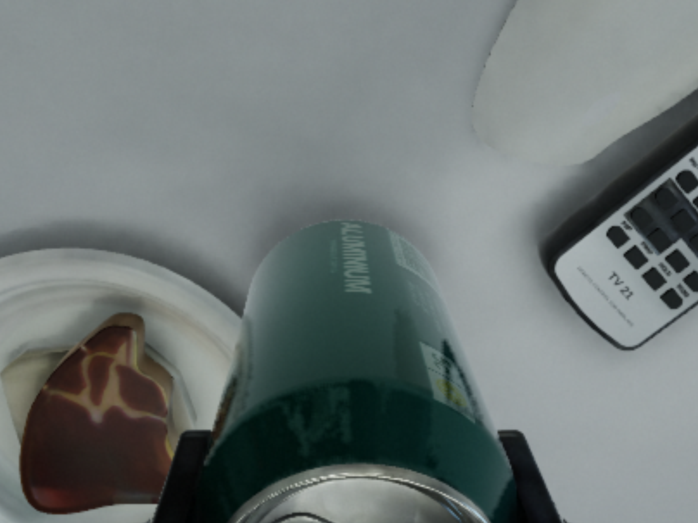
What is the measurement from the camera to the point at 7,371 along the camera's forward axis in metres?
0.244

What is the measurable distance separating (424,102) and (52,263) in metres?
0.137

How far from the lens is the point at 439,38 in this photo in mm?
209

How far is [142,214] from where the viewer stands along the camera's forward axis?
0.231 m

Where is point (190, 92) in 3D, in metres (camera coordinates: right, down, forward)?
(-0.052, -0.056, 0.215)

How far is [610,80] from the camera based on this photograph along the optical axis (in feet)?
0.706

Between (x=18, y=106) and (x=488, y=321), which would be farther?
(x=488, y=321)

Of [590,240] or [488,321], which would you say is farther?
[488,321]

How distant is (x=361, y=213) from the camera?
0.233m

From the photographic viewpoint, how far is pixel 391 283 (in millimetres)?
166

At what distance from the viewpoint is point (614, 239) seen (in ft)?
0.698

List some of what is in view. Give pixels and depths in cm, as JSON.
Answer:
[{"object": "white oval slab", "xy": [691, 25], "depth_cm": 20.9}, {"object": "toy steak", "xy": [102, 454], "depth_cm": 24.7}]

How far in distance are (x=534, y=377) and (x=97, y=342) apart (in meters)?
0.166

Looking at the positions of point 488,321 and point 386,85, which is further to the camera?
point 488,321

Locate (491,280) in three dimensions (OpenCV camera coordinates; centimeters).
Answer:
(5.3, 0.7, 24.4)

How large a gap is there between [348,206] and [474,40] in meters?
0.069

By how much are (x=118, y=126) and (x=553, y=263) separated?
15.2cm

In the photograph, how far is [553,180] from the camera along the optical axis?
0.229m
